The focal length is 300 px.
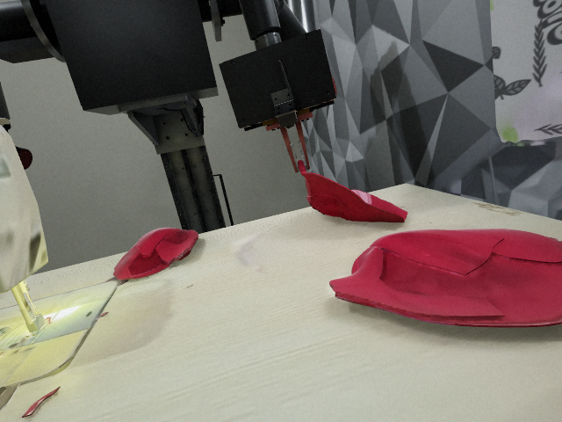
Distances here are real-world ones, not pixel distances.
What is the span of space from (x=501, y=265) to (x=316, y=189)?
10.24 inches

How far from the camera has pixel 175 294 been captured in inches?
13.62

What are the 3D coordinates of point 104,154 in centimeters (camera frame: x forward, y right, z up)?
(173.9, -101.2, 32.6)

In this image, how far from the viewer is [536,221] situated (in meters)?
0.355

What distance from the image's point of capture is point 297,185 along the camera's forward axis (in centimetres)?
198.4

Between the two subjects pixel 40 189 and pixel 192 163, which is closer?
pixel 192 163

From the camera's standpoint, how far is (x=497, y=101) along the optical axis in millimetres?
515

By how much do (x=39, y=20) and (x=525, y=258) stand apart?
0.879 metres

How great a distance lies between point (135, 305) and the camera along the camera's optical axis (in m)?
0.340

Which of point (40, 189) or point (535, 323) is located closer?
point (535, 323)

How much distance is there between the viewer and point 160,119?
87.7 centimetres

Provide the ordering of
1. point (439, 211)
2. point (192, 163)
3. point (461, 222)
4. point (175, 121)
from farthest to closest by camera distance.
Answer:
point (192, 163)
point (175, 121)
point (439, 211)
point (461, 222)

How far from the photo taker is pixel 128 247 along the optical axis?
1890 millimetres

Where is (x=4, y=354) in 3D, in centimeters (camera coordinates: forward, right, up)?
(29.2, -26.7, -13.9)

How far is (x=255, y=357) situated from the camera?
0.748 feet

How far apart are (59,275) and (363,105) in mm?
954

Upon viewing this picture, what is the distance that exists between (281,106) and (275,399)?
333 millimetres
